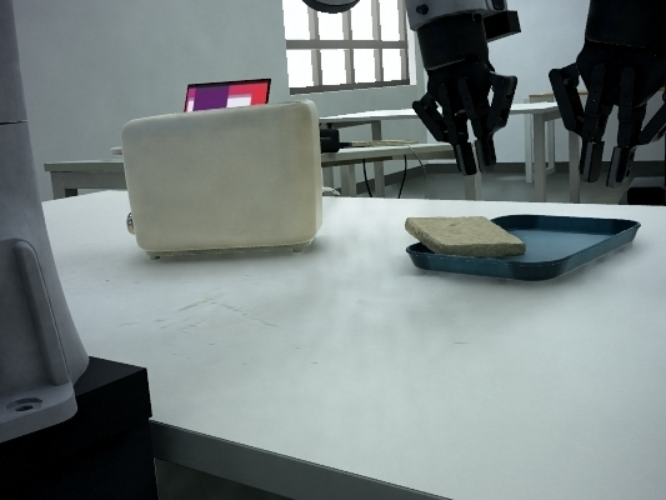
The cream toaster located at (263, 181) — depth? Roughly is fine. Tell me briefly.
0.94 metres, roughly.

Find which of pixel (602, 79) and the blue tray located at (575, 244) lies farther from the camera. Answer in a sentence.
The blue tray located at (575, 244) lies farther out.

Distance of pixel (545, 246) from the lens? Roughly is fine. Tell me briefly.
0.88 metres or so.

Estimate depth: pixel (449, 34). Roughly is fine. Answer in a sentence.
Its depth is about 0.92 metres.

